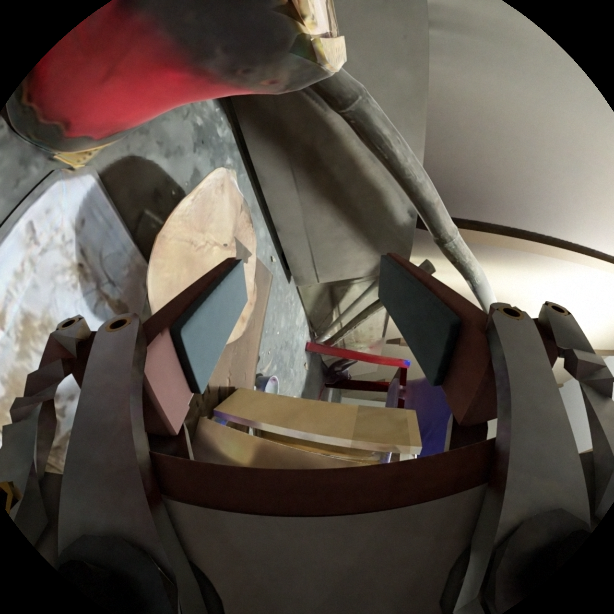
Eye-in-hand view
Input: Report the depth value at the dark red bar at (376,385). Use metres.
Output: 1.406 m.
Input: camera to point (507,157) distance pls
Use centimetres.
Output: 40.6 cm.
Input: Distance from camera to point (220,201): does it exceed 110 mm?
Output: Yep.
